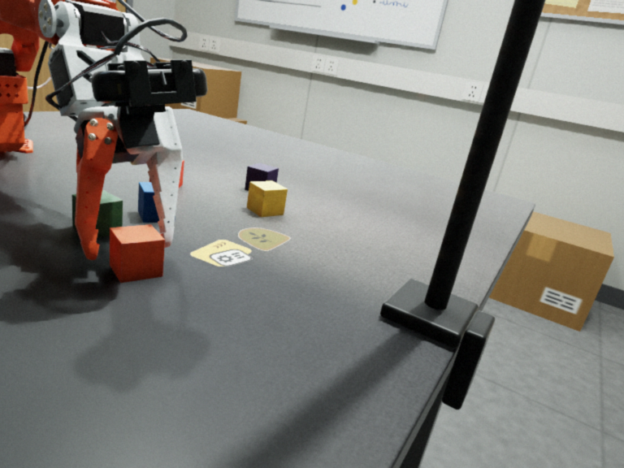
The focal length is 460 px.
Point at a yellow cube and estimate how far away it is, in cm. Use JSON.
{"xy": [263, 192], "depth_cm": 46.9}
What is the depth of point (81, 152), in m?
0.32
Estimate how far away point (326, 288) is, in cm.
35.5
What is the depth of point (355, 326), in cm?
31.1
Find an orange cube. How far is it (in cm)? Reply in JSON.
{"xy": [135, 257], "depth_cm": 31.3}
